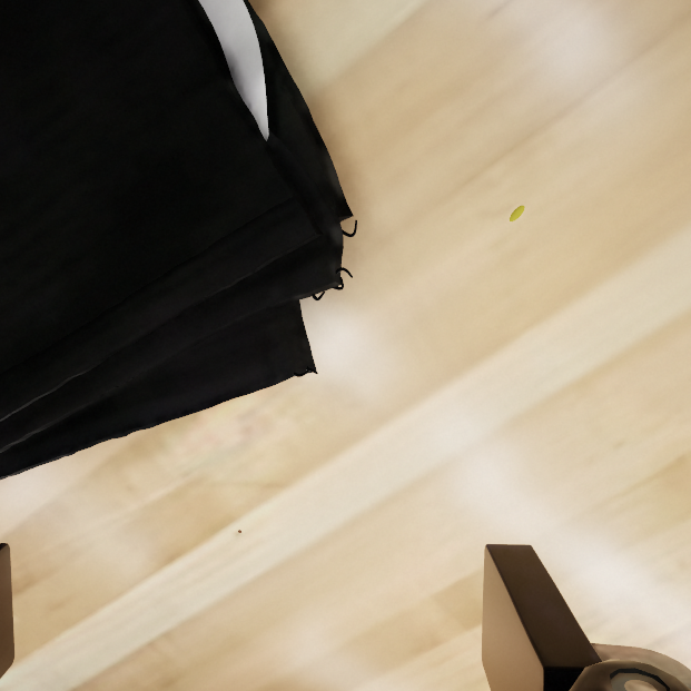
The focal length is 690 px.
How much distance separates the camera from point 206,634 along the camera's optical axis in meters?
0.305

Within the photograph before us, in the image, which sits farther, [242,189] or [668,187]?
[668,187]

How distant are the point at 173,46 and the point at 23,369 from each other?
10.6cm

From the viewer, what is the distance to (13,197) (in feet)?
0.634

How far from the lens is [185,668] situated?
0.315 metres

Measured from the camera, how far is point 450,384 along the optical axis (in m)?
0.248

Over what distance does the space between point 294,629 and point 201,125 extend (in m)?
0.219

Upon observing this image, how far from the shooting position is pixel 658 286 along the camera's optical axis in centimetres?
23.1

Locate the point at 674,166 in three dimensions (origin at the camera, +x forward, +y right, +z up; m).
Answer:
(0.214, 0.103, 0.056)

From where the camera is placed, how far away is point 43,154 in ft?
0.619

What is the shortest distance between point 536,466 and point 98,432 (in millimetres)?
159

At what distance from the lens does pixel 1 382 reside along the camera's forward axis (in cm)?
21.3

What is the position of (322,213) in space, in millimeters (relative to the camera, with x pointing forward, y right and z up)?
(200, -7, 39)

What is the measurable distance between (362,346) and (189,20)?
4.59 inches

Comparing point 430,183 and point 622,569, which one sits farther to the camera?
point 622,569

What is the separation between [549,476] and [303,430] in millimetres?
96

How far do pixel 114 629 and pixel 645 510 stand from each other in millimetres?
232

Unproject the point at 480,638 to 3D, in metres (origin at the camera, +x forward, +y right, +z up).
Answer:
(0.301, 0.059, -0.128)

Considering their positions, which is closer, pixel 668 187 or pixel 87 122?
pixel 87 122

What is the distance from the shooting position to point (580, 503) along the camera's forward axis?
0.883ft

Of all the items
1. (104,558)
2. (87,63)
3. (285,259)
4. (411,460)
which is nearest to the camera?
(87,63)

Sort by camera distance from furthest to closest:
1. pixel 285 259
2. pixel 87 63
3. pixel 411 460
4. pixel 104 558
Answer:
pixel 104 558, pixel 411 460, pixel 285 259, pixel 87 63

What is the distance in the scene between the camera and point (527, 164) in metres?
0.215
